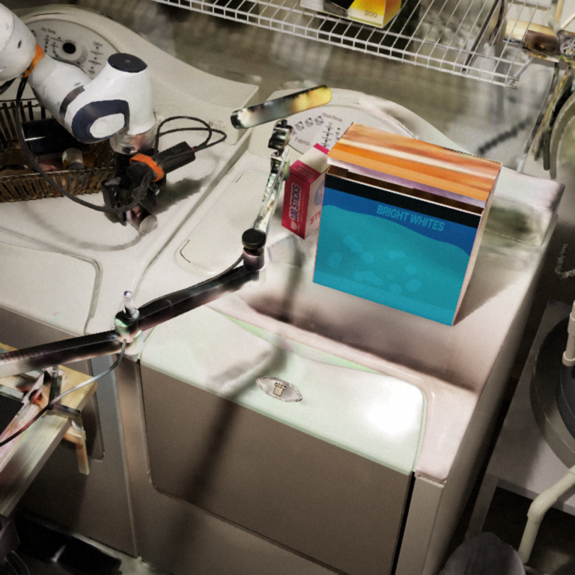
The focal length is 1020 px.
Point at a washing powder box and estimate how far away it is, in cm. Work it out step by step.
Pixel: (394, 224)
Edge pixels: (375, 302), (420, 140)
Size in pixels = √((420 - 375)² + (302 - 140)²) = 168 px
Real size ≈ 31.4 cm
Distance = focal length · real size / size in pixels = 1020 · 31.4 / 168 = 190.6 cm
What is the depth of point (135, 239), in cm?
202.9
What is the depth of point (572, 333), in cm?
210.2
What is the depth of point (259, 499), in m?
2.06
